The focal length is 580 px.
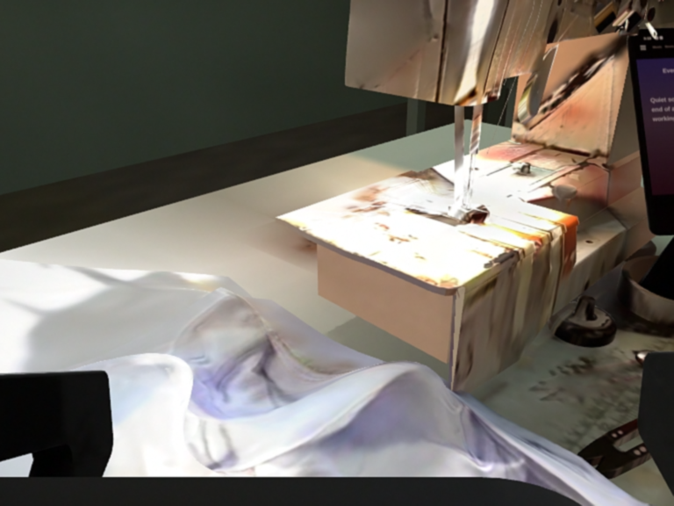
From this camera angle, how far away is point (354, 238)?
0.360 metres

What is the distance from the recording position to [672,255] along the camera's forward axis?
1.440 feet

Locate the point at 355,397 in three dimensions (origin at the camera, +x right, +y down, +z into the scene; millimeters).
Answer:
(10, 74, 296)

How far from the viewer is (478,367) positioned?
0.345m

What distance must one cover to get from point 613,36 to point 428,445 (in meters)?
0.373

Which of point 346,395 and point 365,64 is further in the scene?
point 365,64

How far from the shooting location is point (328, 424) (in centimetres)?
28.8

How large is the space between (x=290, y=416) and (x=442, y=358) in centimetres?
11.3

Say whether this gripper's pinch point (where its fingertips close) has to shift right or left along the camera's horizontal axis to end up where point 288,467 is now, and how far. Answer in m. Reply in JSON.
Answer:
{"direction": "left", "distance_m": 0.029}

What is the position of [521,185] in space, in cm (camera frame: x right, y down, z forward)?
(14.3, -5.2, 44.7)

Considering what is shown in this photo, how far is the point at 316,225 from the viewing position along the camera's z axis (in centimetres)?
37.9

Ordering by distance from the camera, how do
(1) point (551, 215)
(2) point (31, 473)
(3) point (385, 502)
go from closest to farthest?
(3) point (385, 502) → (2) point (31, 473) → (1) point (551, 215)

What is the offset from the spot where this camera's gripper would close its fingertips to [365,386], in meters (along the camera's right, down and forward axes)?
(0.008, 0.044, 0.201)

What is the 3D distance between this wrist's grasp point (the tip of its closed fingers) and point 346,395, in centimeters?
20.6

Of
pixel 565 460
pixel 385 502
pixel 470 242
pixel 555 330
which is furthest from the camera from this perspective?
pixel 555 330

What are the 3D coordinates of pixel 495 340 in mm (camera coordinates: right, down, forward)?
(96, 53, 351)

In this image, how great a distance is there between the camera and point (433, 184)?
44.9cm

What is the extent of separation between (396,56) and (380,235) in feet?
0.358

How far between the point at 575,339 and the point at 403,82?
0.227m

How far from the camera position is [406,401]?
0.960 ft

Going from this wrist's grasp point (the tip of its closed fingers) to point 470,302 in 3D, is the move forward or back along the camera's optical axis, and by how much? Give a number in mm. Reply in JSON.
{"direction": "forward", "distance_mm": 220}

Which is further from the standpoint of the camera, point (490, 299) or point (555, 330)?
point (555, 330)

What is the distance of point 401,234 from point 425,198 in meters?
0.070

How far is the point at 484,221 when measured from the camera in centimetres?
38.2

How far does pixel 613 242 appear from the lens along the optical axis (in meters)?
0.453
